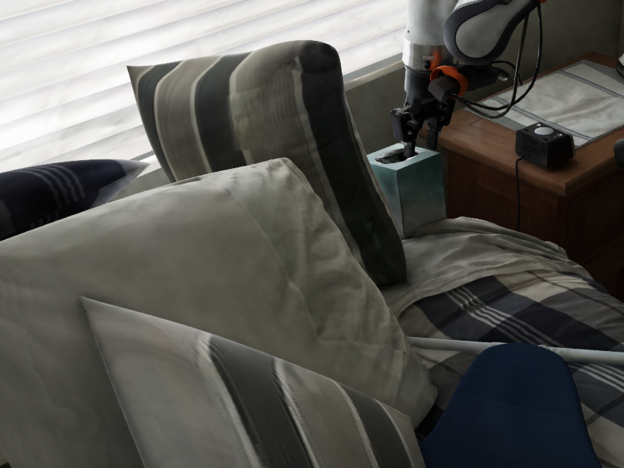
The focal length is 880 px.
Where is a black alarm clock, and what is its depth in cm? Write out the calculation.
Position in the image: (549, 149)
Edge pixels: (516, 132), (571, 157)
Apparent size = sqrt((571 - 516)^2 + (157 - 132)^2) = 60 px
Real size: about 12.6 cm
Distance = focal length * real size / apparent size = 880 * 12.6 / 60 = 184.8 cm
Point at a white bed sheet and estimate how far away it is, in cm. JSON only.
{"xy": [448, 254], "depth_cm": 152.1}
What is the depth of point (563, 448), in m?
1.058
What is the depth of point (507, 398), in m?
1.152
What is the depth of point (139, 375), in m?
0.796
